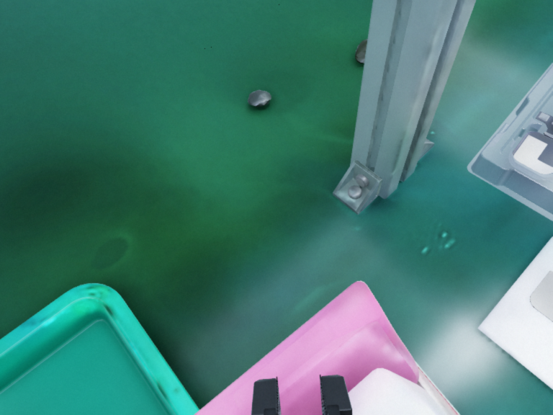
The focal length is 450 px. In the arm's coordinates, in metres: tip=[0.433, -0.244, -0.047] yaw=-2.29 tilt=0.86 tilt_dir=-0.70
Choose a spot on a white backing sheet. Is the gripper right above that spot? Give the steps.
White backing sheet: at (534, 328)
Going straight down, the gripper lands at: (300, 398)
Error right in the picture ≈ 0.172 m
Error up in the picture ≈ 0.050 m
Picture right, in the arm's axes = (cos(yaw), sin(yaw)) = (cos(-2.29), sin(-2.29)) = (-0.659, -0.752)
Picture up, in the arm's axes = (-sin(yaw), cos(yaw)) = (0.752, -0.659)
Move = error right · picture right + error up · picture up = 0.172 · (-0.659, -0.752) + 0.050 · (0.752, -0.659) = (-0.076, -0.162) m
Target = tip + move = (0.433, -0.244) + (-0.076, -0.162) = (0.357, -0.406) m
Length of the move = √((-0.076)² + (-0.162)²) = 0.179 m
Lined up (within 0.02 m)? 0.179 ≥ 0.02, so no
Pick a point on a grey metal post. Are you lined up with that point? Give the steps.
Grey metal post: at (430, 35)
Going straight down, the gripper lands at: (300, 398)
Error right in the picture ≈ 0.083 m
Error up in the picture ≈ 0.169 m
Picture right, in the arm's axes = (cos(yaw), sin(yaw)) = (cos(-2.29), sin(-2.29)) = (-0.659, -0.752)
Picture up, in the arm's axes = (-sin(yaw), cos(yaw)) = (0.752, -0.659)
Move = error right · picture right + error up · picture up = 0.083 · (-0.659, -0.752) + 0.169 · (0.752, -0.659) = (0.072, -0.174) m
Target = tip + move = (0.433, -0.244) + (0.072, -0.174) = (0.505, -0.418) m
Length of the move = √(0.072² + (-0.174)²) = 0.188 m
Lined up (within 0.02 m)? 0.188 ≥ 0.02, so no
